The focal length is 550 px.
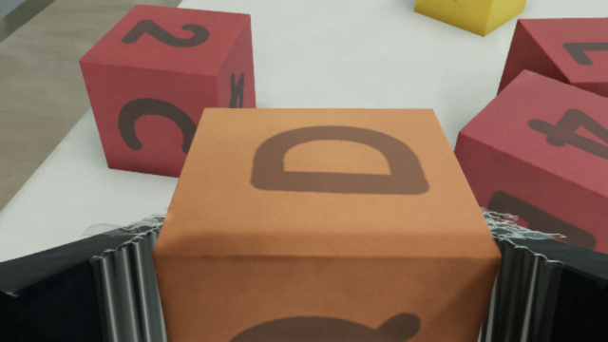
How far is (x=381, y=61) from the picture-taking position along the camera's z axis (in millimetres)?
294

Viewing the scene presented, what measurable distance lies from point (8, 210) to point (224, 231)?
15.6cm

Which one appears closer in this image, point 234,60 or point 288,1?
point 234,60

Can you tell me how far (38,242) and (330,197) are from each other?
142 mm

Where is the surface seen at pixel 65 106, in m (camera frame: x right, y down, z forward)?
(-0.686, -0.184, 1.579)

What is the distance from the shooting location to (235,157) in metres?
0.10

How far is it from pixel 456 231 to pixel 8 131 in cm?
162.9

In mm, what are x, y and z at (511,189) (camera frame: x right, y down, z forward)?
(60, 5, 160)

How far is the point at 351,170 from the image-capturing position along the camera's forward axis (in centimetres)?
9.7

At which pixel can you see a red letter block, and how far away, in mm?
(186, 66), 189 mm

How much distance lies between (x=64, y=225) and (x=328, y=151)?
0.440ft

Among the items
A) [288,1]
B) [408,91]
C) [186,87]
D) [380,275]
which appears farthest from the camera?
[288,1]

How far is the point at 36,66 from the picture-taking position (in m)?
1.75

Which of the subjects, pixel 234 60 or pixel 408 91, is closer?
pixel 234 60

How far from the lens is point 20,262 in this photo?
0.216ft

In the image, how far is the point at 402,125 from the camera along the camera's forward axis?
11.2cm

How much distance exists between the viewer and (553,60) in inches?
7.68

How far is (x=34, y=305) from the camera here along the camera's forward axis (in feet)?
0.18
